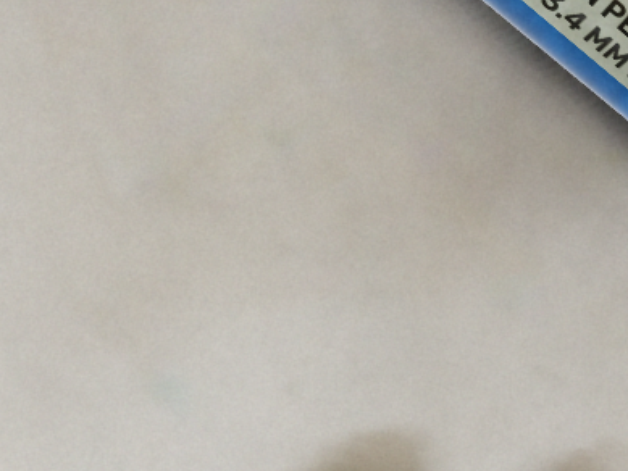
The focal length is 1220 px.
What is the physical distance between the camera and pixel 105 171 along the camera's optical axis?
0.355 ft

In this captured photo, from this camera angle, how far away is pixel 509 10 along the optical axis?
9.3 cm

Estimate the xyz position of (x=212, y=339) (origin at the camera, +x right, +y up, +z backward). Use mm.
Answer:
(-9, -10, -113)

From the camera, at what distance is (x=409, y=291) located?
11.0 cm

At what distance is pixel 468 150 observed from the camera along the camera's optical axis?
10.6cm

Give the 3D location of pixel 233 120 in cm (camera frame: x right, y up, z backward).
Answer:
(-0.7, 1.0, -10.6)

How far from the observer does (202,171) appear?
108 mm

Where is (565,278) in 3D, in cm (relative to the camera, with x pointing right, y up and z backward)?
(2.3, -0.4, -10.9)

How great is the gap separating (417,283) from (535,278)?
0.01 metres

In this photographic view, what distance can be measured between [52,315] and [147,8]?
0.098 ft

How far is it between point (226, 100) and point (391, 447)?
0.119 ft

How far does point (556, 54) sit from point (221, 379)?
0.143 ft

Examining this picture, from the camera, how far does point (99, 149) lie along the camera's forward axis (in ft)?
0.35

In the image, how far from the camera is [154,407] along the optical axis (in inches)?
4.54

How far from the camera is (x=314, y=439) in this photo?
0.379 feet

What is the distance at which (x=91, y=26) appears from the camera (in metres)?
0.10

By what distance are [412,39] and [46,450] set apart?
52mm
